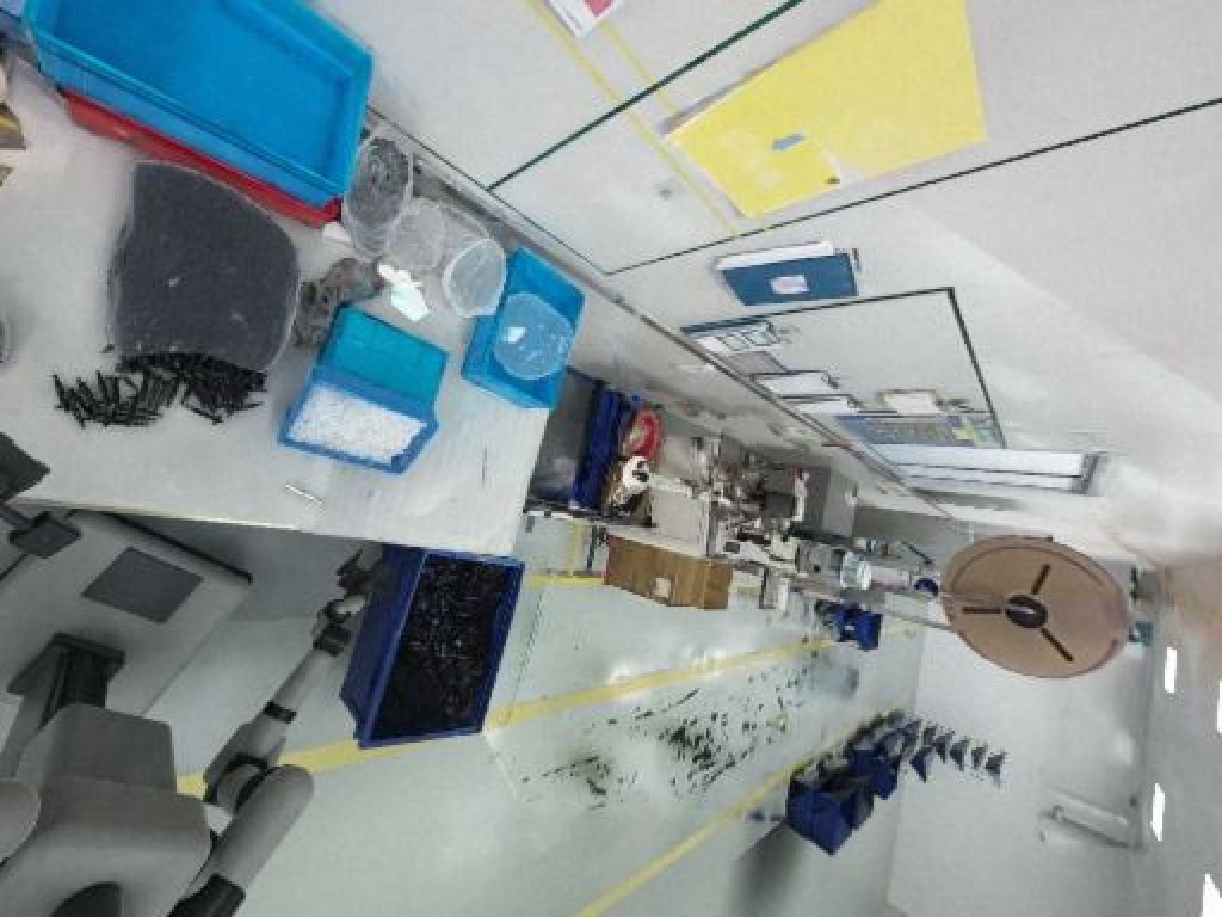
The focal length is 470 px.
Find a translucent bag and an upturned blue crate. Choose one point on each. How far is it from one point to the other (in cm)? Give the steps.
Translucent bag: pixel (523, 333), depth ≈ 120.6 cm
Upturned blue crate: pixel (356, 340), depth ≈ 94.4 cm
Offset in the image plane ≈ 30.2 cm
Depth offset = 120.6 - 94.4 = 26.2 cm
Straight-line distance = sqrt(offset in the image plane^2 + depth offset^2) = sqrt(30.2^2 + 26.2^2) = 40.0 cm
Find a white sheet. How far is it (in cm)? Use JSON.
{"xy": [399, 297], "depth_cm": 105.9}
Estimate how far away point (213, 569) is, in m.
1.44
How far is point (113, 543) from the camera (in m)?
1.27
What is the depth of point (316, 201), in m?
0.84
